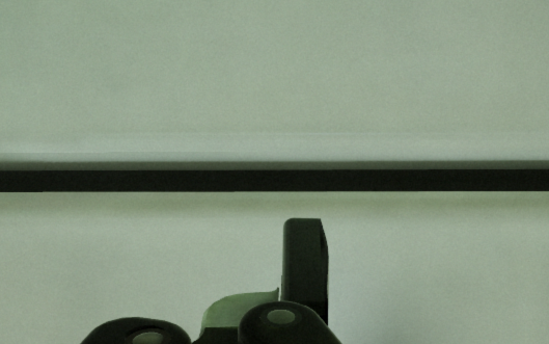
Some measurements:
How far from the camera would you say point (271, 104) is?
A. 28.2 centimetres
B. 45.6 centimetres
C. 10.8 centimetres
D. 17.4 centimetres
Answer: A. 28.2 centimetres
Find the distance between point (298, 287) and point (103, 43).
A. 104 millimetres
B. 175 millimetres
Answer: B. 175 millimetres
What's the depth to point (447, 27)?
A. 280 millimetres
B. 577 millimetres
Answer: A. 280 millimetres
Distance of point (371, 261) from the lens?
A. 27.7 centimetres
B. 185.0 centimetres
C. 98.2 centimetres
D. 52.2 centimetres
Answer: A. 27.7 centimetres
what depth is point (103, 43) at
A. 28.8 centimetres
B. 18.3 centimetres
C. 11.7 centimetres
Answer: A. 28.8 centimetres
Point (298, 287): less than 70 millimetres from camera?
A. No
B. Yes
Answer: A. No
